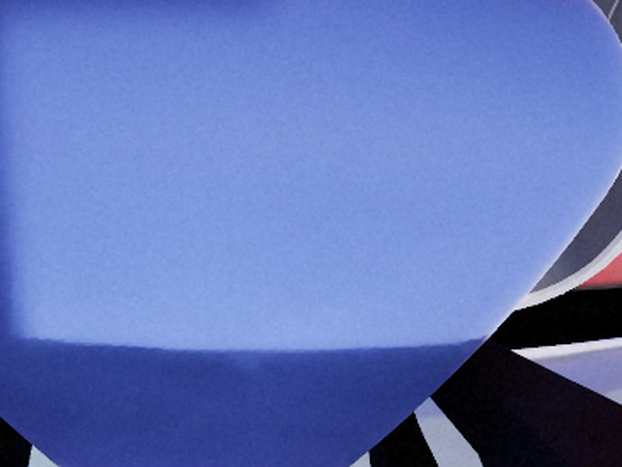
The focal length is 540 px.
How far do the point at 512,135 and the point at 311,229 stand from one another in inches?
0.57

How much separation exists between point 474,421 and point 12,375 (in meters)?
0.059

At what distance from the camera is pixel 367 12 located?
30 millimetres

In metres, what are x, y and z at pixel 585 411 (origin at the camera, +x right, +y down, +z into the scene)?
(0.036, 0.022, 0.060)

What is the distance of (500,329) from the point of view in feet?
2.968

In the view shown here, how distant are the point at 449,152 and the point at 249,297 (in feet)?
0.062

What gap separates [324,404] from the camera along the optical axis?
0.065 metres

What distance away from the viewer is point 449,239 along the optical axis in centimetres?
3.8

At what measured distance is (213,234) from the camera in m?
0.034

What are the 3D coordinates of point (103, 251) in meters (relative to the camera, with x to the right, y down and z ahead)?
(-0.014, 0.001, 0.034)

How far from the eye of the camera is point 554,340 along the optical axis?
0.897 m

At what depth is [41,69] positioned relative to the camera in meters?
0.026

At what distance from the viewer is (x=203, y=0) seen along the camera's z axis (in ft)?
0.091
